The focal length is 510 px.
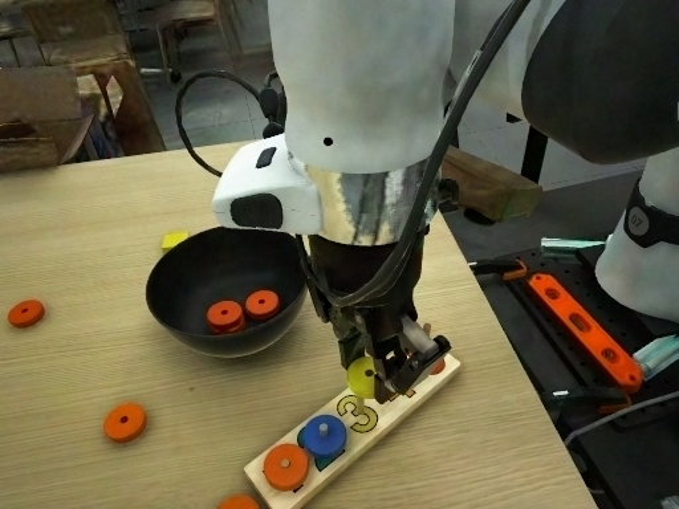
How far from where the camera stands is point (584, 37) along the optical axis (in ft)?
0.635

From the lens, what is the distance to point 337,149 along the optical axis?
247mm

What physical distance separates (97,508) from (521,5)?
466 millimetres

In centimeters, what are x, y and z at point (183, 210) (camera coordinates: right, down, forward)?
(-22.5, -6.4, 74.0)

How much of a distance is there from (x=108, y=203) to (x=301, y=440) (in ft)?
1.660

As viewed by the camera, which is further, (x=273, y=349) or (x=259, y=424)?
(x=273, y=349)

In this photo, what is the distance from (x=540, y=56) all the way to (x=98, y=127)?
115.2 cm

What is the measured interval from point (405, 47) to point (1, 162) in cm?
84.4

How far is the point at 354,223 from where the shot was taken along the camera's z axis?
271 mm

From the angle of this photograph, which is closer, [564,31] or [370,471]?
[564,31]

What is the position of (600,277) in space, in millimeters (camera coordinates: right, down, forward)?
(352, 31, 693)

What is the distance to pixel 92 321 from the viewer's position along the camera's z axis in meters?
0.584

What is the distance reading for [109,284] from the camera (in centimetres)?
62.9

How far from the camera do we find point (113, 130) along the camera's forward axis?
47.08 inches

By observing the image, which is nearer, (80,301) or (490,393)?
(490,393)

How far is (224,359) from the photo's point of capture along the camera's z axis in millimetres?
532

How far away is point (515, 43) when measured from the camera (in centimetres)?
22.3
